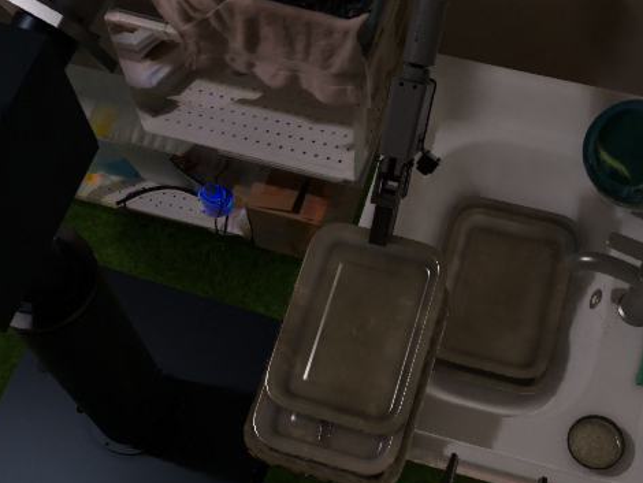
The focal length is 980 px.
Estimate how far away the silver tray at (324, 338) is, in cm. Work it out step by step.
Real span ≈ 18.6 cm
Edges: (287, 306), (427, 346)
Apparent span = √((427 − 287)² + (346 − 306)²) = 146 px
Distance from the camera = focal length × real span ÷ apparent span = 980 × 18.6 ÷ 146 = 124.8 cm
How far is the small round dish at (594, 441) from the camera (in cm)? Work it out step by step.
Real span ≈ 7.6 cm
Edges: (574, 421), (616, 463)
Apparent span = √((616 − 574)² + (463 − 421)²) = 59 px
Distance from the camera = focal length × real span ÷ apparent span = 980 × 7.6 ÷ 59 = 126.2 cm
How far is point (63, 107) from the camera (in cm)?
113.3
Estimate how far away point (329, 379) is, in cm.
124.4
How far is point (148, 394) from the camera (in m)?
1.721
